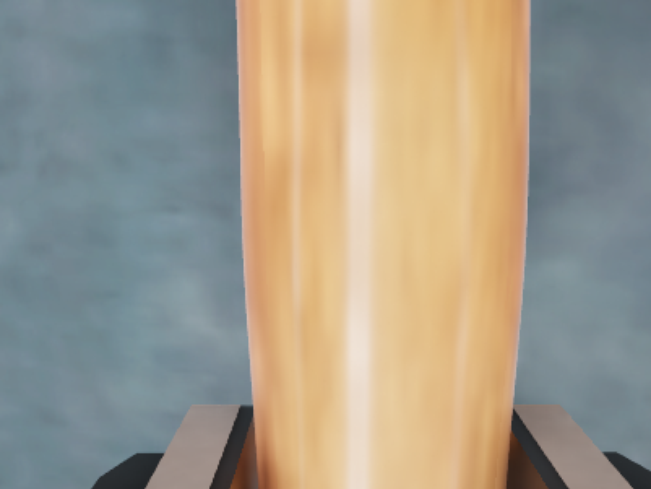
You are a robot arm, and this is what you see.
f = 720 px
[request] Distance between the spot at pixel (637, 454) and the spot at pixel (26, 12) please
(Unit: mm)
[reply] 125
[request] At what distance from the camera does the spot at pixel (54, 276) appear (mm)?
[reply] 120
[request] The spot at pixel (26, 12) — depth (mm)?
[reply] 109
[request] Depth estimate for the spot at pixel (614, 122), please. (Unit: mm)
[reply] 111
[request] Not the pixel distance, the real one: how far is the spot at pixel (614, 122) from the spot at pixel (73, 363) (mm)?
[reply] 98
